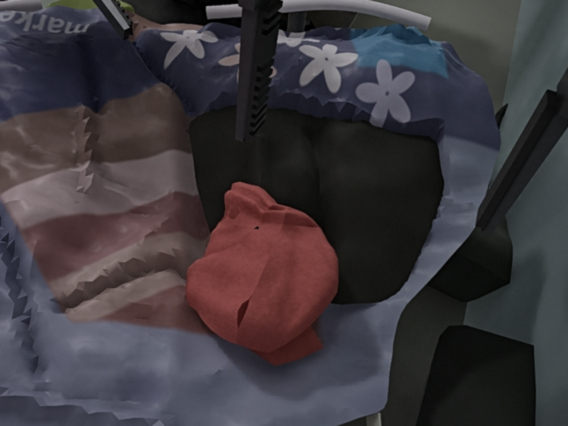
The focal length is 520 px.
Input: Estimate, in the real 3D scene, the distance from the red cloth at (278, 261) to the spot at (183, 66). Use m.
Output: 0.199 m
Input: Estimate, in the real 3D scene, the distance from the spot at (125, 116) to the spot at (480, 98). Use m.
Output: 0.288 m
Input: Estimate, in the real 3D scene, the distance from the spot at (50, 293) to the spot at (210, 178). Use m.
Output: 0.141 m
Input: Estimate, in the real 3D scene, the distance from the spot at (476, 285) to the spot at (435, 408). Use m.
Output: 0.244 m
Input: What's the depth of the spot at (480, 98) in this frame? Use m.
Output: 0.413 m
